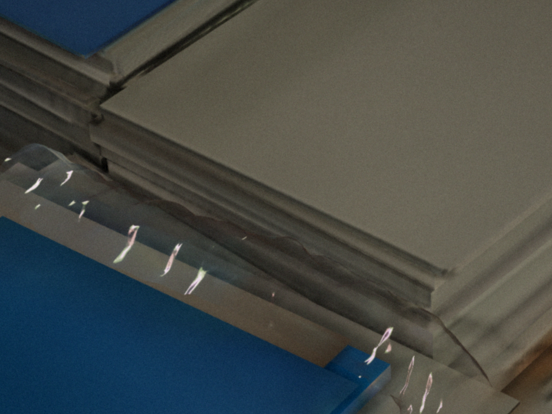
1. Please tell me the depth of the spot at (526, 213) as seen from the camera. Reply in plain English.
Roughly 118.6 centimeters.
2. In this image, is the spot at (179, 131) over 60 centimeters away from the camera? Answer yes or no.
yes
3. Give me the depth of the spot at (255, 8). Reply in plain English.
It's about 133.3 centimeters away.
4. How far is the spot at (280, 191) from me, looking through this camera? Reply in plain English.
The camera is 118.5 centimeters from the spot at (280, 191).
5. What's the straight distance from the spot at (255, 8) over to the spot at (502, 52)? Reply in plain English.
I'd say 15.8 centimeters.
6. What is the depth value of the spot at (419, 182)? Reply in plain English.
118.4 centimeters from the camera.
